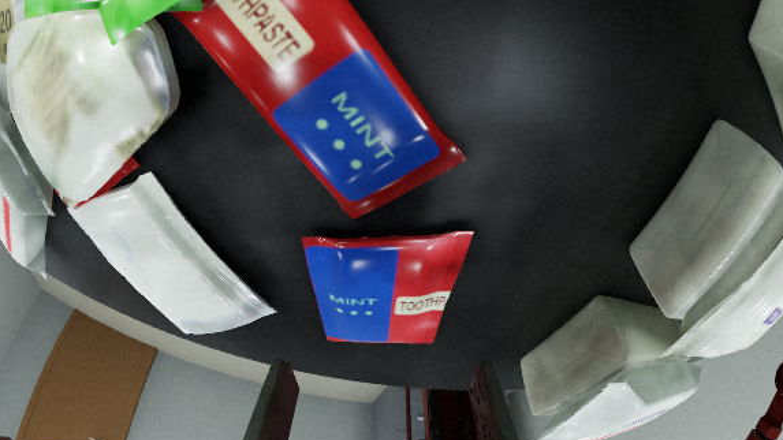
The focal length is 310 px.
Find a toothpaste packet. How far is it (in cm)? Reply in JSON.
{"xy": [386, 283], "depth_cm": 13.3}
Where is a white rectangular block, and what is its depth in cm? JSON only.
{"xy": [588, 339], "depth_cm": 15.2}
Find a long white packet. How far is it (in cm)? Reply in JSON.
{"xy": [182, 272], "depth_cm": 12.9}
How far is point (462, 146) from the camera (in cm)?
10.4
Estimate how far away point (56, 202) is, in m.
0.12
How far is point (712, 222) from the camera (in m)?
0.08
